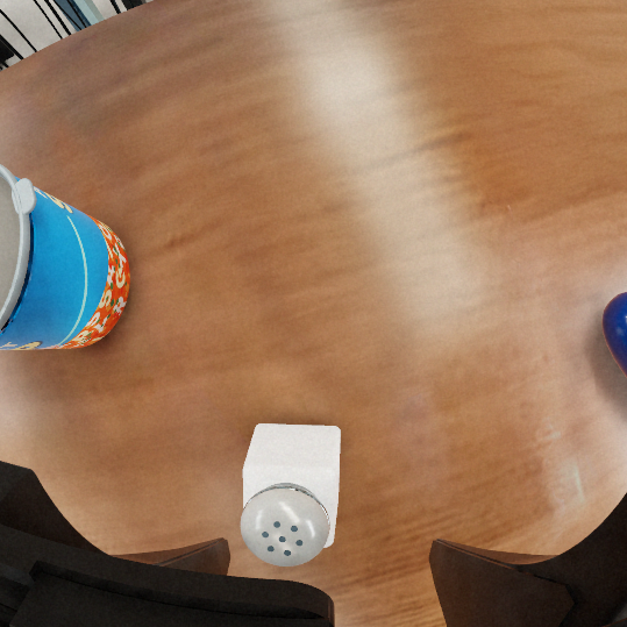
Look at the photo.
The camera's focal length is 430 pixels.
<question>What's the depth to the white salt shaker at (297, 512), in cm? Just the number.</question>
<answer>11.4</answer>
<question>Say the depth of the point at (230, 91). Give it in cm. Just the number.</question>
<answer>19.6</answer>
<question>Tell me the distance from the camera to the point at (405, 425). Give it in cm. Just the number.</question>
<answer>18.7</answer>
